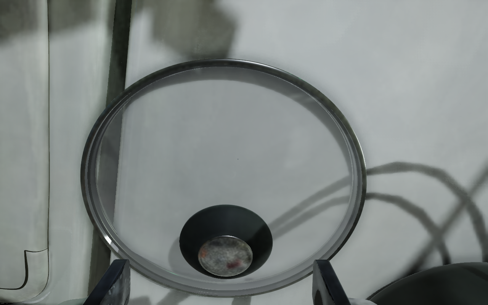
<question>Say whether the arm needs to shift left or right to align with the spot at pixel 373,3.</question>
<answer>Easy: right.</answer>
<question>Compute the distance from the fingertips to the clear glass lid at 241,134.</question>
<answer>About 0.070 meters straight-line.</answer>
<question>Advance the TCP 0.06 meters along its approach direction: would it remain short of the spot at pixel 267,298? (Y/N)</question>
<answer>Y</answer>
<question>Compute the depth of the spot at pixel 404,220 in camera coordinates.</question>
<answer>About 0.251 meters.</answer>
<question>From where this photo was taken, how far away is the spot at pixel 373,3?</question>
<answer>0.183 meters.</answer>
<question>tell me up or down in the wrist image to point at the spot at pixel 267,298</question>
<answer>Move the hand down.</answer>
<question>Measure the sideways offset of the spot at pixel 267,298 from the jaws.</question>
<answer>Should be 0.029 meters right.</answer>
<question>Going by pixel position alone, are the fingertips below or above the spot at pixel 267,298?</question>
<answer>In the 2D image, the fingertips are above the spot at pixel 267,298.</answer>
